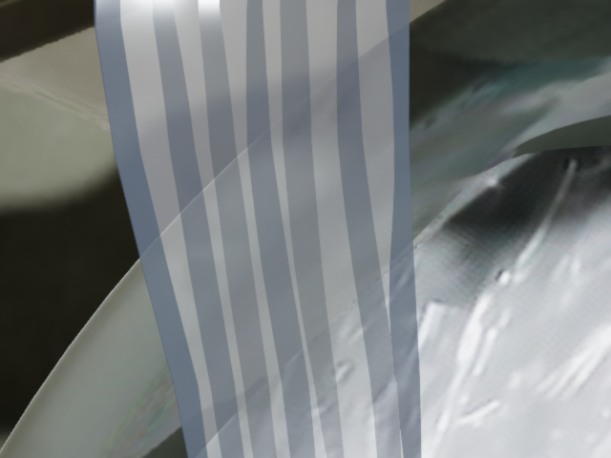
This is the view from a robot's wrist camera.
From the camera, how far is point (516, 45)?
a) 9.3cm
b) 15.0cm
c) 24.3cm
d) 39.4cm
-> b) 15.0cm
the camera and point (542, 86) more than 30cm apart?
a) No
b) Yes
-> a) No
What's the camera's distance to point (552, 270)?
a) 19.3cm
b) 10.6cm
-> a) 19.3cm
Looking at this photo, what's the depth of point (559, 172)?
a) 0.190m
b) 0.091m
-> a) 0.190m
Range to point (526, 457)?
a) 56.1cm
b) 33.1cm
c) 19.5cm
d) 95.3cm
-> c) 19.5cm
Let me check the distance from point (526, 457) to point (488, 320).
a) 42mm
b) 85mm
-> a) 42mm
